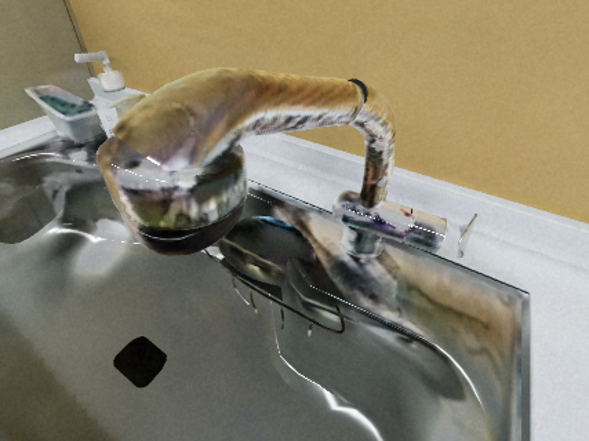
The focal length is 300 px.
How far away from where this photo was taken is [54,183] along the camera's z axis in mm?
579

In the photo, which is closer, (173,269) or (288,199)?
(288,199)

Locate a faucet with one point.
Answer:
(191,163)

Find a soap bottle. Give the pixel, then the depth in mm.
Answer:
(108, 79), 423 mm

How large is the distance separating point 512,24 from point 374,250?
27.9 cm

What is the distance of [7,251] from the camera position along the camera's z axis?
1.920ft

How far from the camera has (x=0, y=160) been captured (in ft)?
1.744

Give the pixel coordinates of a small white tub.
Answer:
(65, 106)

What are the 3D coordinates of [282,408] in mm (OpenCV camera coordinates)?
(-20, 271, 445)

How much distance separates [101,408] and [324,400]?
32.3 centimetres

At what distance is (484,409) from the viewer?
288 millimetres

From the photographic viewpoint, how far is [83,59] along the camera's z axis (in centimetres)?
39.1

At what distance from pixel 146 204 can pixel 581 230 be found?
46.8cm

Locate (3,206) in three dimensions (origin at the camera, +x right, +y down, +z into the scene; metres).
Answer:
(-0.578, -0.029, 0.555)

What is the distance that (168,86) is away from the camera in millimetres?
113

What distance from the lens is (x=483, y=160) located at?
39.9 cm

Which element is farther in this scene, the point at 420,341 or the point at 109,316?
the point at 109,316

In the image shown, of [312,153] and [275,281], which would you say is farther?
[312,153]

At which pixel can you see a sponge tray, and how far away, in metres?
(73, 135), 0.580 metres

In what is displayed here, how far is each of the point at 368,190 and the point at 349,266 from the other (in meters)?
0.107

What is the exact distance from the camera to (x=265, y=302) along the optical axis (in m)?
0.561
